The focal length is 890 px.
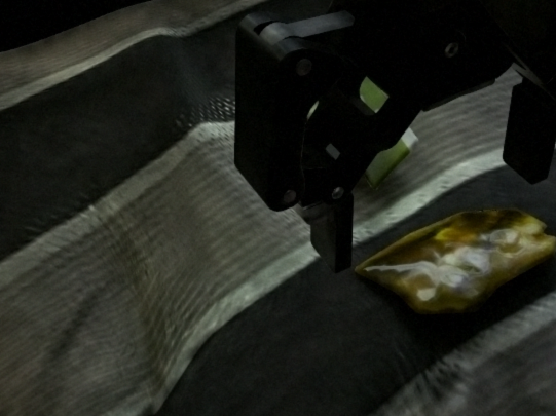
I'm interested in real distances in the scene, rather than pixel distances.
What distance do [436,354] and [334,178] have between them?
100 millimetres

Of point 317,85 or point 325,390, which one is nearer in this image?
point 317,85

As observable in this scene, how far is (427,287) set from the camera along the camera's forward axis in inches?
14.21

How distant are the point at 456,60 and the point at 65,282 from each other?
0.689ft

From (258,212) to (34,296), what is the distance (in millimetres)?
108

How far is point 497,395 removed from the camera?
349 mm

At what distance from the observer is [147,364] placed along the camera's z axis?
389 mm

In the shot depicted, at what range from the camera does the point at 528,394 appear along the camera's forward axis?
0.353m

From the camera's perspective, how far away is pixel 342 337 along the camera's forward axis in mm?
353

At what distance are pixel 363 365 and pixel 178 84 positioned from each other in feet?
0.587

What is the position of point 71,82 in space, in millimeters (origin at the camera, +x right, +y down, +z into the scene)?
(-103, -62, 438)

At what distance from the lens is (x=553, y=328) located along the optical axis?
14.44 inches

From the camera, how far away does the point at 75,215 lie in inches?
16.37

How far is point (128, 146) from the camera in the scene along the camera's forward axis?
42.7 centimetres

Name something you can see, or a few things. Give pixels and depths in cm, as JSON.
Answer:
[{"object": "yellow packet", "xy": [461, 241], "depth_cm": 37.8}]

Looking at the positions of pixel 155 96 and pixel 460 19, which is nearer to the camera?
pixel 460 19

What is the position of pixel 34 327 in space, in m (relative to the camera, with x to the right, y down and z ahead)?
(-0.109, 0.053, 0.392)

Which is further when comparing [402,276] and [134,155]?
[134,155]
